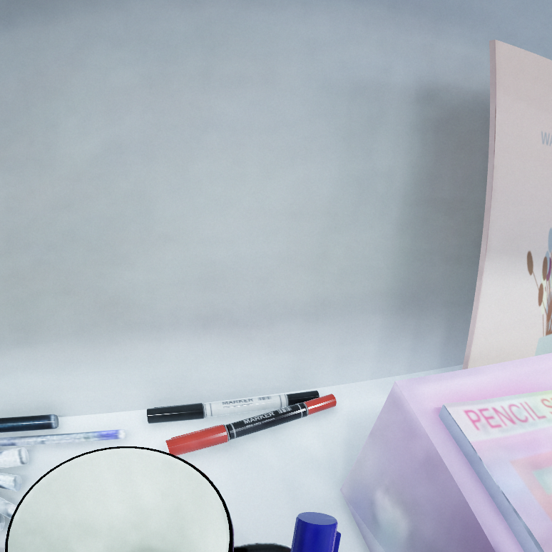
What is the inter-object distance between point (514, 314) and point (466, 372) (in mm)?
66

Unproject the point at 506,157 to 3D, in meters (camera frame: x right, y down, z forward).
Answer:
(0.135, -0.074, 0.218)

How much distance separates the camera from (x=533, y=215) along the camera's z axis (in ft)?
0.782

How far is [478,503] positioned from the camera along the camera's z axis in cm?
14.4

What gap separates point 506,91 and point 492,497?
8.51 inches

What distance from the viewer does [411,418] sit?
0.197m

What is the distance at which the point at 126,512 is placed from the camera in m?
0.181

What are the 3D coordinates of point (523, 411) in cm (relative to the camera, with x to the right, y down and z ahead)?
(12.8, 6.6, 18.2)

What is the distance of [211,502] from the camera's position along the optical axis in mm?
155

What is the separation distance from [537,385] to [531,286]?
7.4 centimetres

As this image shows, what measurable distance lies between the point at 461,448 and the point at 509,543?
5.4cm

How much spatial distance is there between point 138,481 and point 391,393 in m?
0.141

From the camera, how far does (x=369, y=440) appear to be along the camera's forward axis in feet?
0.755

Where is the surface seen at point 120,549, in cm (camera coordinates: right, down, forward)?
(-8.7, 14.6, 18.4)

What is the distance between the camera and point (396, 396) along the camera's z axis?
0.214m

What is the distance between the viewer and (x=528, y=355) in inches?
10.87

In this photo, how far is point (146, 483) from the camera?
0.176 m

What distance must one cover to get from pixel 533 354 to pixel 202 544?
268mm
